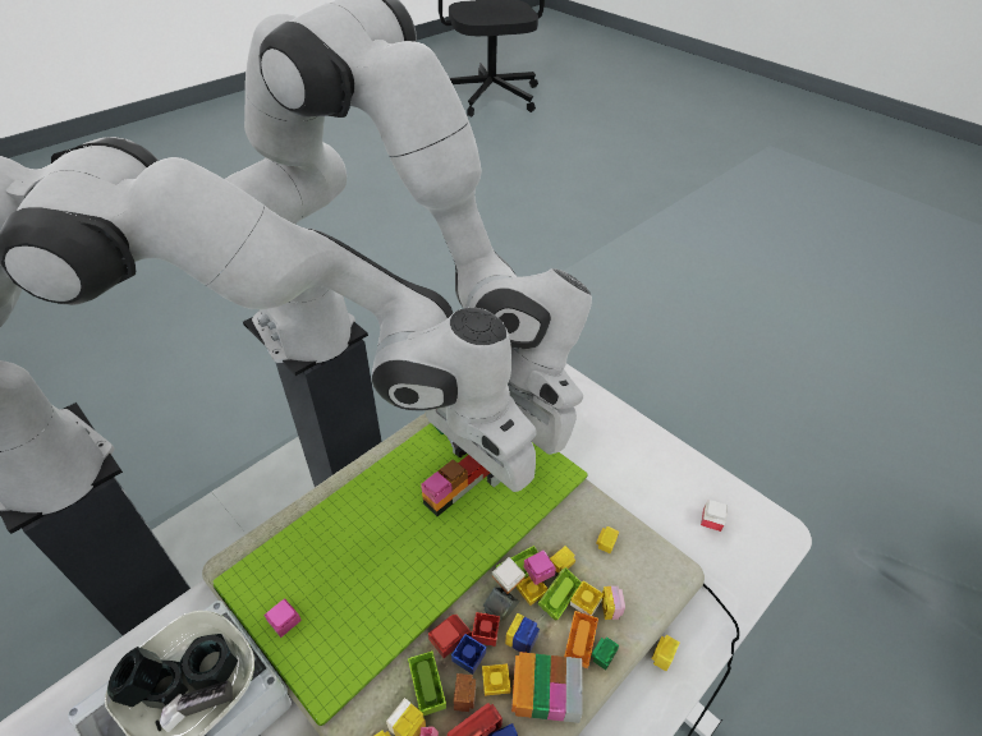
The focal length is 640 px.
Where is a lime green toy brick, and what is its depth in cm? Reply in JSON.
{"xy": [422, 666], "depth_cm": 78.3}
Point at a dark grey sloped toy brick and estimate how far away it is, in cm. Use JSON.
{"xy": [495, 606], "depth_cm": 84.4}
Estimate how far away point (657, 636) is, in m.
0.844
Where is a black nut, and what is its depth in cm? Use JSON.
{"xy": [224, 647], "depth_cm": 74.4}
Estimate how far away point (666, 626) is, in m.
0.855
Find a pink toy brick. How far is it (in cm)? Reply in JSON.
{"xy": [280, 622], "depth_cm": 81.0}
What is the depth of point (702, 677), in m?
0.845
